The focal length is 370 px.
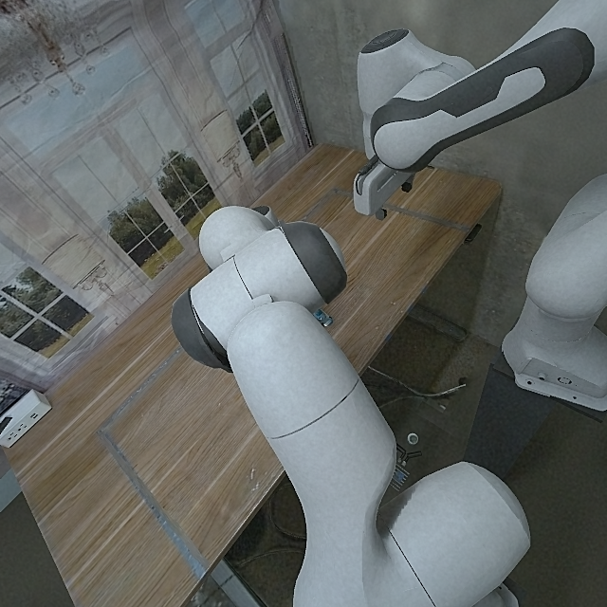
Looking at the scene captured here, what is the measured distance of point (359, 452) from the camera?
0.327 meters

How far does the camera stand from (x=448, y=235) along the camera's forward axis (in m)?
1.068

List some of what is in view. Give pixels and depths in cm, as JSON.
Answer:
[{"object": "white box", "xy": [9, 429], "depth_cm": 100.2}]

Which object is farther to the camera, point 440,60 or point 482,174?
point 482,174

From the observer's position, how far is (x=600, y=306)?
484mm

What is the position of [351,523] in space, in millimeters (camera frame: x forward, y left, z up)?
(325, -42, -191)

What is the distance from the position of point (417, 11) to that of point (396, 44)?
0.624m

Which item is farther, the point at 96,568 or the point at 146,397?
the point at 146,397

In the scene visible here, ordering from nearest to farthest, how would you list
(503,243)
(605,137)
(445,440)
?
(605,137), (503,243), (445,440)

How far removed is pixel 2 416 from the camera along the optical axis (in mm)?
1036

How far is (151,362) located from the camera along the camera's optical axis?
3.521 feet

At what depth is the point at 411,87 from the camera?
1.607ft

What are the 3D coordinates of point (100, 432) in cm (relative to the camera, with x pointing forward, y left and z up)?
(97.9, 53.2, -33.6)

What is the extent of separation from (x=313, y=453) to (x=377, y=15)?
1.181m

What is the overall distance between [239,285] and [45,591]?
2.037 meters

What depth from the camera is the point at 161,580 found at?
73.8cm

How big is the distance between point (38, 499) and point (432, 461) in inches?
52.45

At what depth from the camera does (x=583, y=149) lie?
92.9 cm
